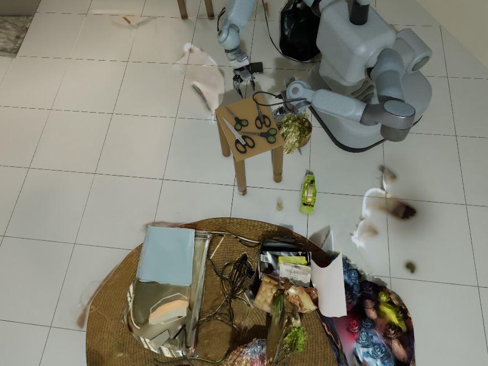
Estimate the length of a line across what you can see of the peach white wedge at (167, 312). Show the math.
Physical size ≈ 19.1 cm
Edge pixels: (148, 318), (188, 307)
Apparent size = √((188 − 148)² + (318 − 307)²) = 41 px
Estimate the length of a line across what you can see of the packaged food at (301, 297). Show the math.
Physical size ≈ 15.5 cm
Edge pixels: (284, 292), (318, 303)
Apparent size = √((318 − 284)² + (303 − 292)²) = 36 px
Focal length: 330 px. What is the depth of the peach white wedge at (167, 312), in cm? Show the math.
Depth = focal length × physical size / apparent size = 330 × 19.1 / 41 = 153.7 cm
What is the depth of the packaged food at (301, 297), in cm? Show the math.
Depth = focal length × physical size / apparent size = 330 × 15.5 / 36 = 142.1 cm
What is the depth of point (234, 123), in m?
1.57
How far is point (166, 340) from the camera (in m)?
1.62
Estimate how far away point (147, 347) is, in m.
1.63
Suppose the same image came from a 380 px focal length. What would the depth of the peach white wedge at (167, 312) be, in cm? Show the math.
Depth = focal length × physical size / apparent size = 380 × 19.1 / 41 = 177.0 cm
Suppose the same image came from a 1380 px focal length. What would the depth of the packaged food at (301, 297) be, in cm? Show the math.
Depth = focal length × physical size / apparent size = 1380 × 15.5 / 36 = 594.2 cm
